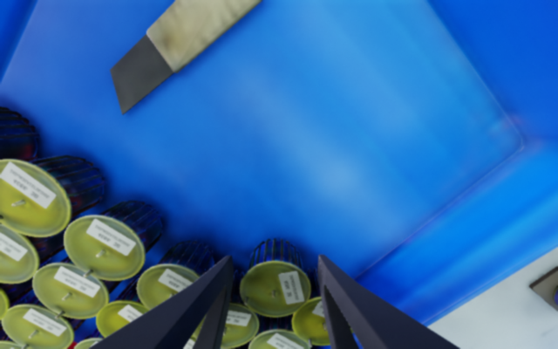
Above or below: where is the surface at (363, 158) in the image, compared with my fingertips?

above

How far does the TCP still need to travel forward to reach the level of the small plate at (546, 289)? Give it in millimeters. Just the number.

15

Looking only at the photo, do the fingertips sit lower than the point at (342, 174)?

yes

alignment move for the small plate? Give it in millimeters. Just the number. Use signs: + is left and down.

(-186, 36)

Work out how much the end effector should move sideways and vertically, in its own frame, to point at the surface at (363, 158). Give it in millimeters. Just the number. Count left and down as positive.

(-47, -57)

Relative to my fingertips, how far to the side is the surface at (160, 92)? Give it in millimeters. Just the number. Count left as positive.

55

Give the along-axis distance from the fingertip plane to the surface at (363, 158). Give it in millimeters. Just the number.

14

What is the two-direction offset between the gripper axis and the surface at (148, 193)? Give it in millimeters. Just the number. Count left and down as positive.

(72, -37)

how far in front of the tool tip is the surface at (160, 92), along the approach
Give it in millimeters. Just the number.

14

